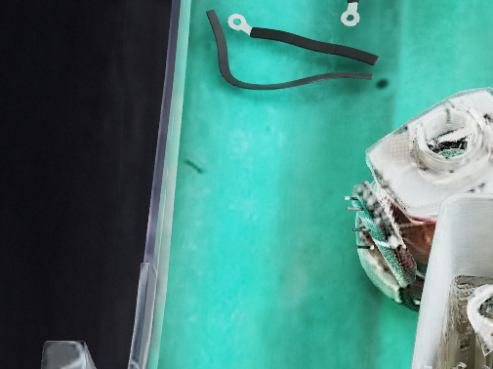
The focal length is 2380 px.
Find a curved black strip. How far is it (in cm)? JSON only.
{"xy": [212, 18], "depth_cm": 118.6}
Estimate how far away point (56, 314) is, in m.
1.03
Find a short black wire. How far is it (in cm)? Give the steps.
Position in the image: (302, 41)
Opposite edges: (227, 20), (375, 64)
Size in the image = sqrt((375 - 227)^2 + (64 - 20)^2) = 154 px
Actual size ≈ 7.9 cm
Distance = focal length * actual size / size in the image = 2380 * 7.9 / 154 = 122.1 cm
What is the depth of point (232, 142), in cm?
115.9
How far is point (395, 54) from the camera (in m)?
1.18
